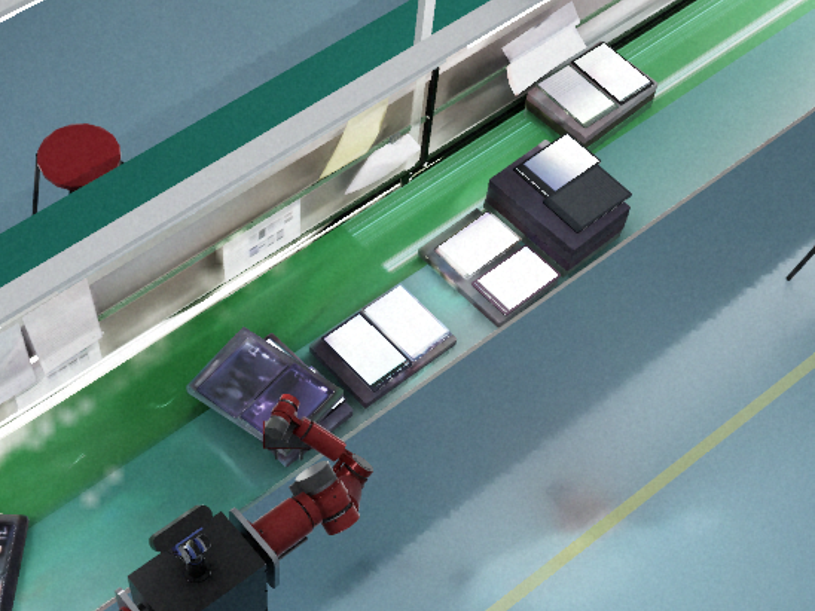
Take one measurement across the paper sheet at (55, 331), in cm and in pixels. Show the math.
Actual size ≈ 21.0 cm
Endpoints: (33, 346), (95, 307)
Size in pixels = sqrt((95 - 33)^2 + (346 - 307)^2) = 73 px
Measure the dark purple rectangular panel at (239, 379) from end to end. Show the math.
Actual size ≈ 24.6 cm
Endpoints: (215, 404), (269, 350)
Size in pixels = sqrt((269 - 215)^2 + (404 - 350)^2) = 76 px
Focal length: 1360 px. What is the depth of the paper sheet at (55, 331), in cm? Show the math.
Distance = focal length * actual size / size in pixels = 1360 * 21.0 / 73 = 391.2 cm
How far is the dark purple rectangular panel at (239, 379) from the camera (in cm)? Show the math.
Distance = focal length * actual size / size in pixels = 1360 * 24.6 / 76 = 440.2 cm
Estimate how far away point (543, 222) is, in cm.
437.6
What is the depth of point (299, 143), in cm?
321.4
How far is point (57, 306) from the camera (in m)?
3.790
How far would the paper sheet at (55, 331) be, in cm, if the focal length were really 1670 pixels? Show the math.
Distance = focal length * actual size / size in pixels = 1670 * 21.0 / 73 = 480.4 cm
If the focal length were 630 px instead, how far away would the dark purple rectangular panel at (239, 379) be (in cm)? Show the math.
Distance = focal length * actual size / size in pixels = 630 * 24.6 / 76 = 203.9 cm
